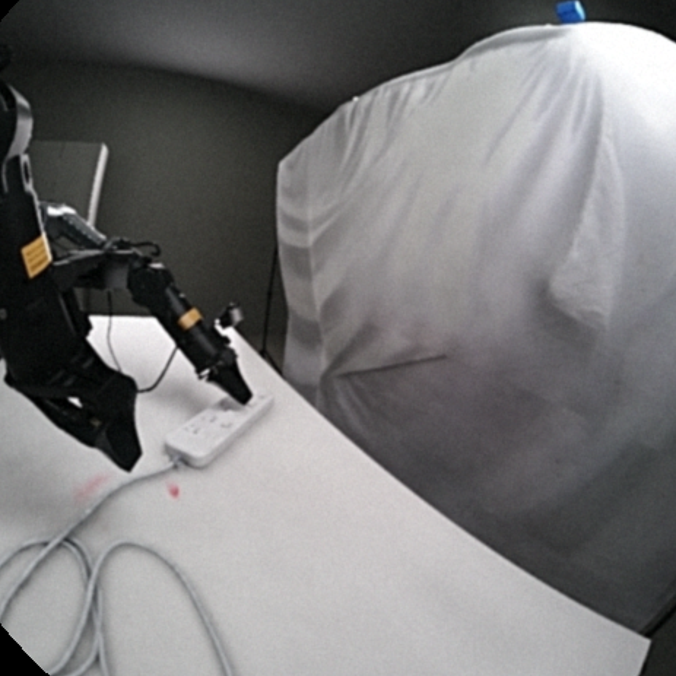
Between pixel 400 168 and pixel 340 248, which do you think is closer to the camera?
pixel 400 168

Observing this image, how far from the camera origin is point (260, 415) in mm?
550

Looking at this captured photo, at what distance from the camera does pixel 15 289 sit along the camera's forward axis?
116 millimetres

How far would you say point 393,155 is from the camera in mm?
752

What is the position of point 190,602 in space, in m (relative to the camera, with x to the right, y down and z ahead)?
(-0.134, 0.227, 0.202)

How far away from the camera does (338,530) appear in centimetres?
32.8

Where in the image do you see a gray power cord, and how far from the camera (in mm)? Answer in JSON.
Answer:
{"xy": [222, 654], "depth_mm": 157}

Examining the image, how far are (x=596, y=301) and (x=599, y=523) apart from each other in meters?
0.428

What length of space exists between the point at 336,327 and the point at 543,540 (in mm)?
890

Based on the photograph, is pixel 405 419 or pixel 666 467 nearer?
pixel 666 467

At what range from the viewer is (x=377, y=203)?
0.811 metres

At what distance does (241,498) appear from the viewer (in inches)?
13.97

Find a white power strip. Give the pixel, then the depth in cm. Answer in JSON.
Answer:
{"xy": [199, 441], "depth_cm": 40.7}

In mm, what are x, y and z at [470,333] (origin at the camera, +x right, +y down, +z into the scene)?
(266, -7, 625)

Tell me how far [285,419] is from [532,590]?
0.461 m

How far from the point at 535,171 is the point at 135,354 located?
0.927 metres

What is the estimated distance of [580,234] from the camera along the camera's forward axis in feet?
1.241

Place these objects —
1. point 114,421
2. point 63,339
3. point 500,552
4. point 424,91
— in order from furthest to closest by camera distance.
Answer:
point 424,91
point 500,552
point 114,421
point 63,339

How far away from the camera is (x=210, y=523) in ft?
0.997
